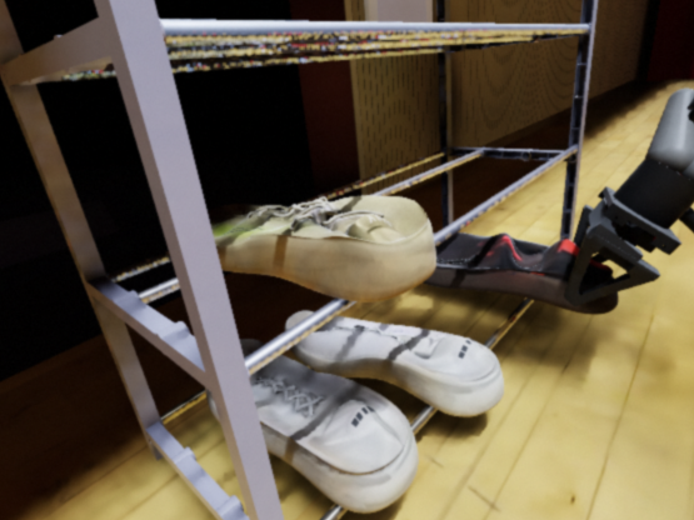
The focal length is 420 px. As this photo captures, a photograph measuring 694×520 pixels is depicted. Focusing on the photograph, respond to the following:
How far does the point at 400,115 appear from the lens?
1.119m

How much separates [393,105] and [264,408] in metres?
0.917

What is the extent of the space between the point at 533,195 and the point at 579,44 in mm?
591

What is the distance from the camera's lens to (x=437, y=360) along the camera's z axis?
1.330ft

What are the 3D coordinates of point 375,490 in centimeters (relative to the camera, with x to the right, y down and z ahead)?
(2.1, 16.4, 29.9)

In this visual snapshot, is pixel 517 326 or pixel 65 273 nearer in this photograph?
pixel 517 326

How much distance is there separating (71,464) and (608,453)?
51.9 cm

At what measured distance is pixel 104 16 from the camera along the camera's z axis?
14.7 cm

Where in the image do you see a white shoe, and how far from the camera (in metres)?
[440,366], 0.397 metres

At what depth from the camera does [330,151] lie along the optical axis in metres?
1.073

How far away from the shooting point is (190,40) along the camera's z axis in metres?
0.165

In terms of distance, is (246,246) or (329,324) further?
(329,324)

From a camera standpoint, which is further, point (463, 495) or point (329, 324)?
point (329, 324)

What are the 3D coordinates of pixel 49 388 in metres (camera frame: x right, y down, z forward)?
(-0.387, 0.167, 0.547)

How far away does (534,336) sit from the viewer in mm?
539

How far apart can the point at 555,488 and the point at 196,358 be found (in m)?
0.317

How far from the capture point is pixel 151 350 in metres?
0.602

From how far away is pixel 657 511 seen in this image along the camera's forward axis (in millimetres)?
324

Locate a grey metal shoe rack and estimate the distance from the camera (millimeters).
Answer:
(161, 141), 162 millimeters

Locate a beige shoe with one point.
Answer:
(298, 248)
